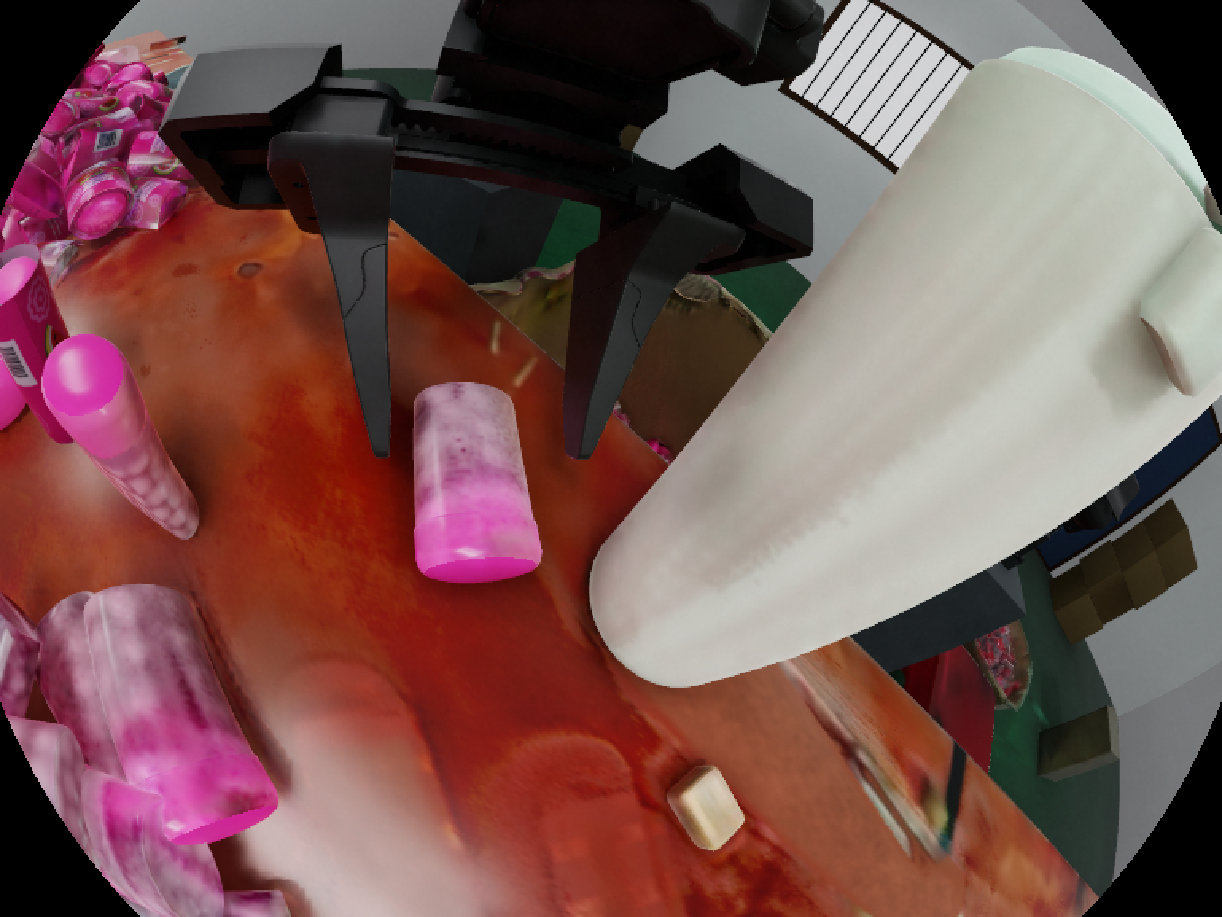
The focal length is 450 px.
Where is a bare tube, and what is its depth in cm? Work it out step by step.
Pixel: (470, 446)
Edges: (413, 482), (526, 482)
Apparent size = 526 − 413 = 113 px
Real size ≈ 3.5 cm
Distance = focal length × real size / apparent size = 450 × 3.5 / 113 = 13.9 cm
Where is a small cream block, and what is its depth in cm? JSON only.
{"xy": [696, 790], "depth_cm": 10.9}
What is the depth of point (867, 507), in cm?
6.0
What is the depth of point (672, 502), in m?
0.101
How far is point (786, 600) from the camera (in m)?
0.078
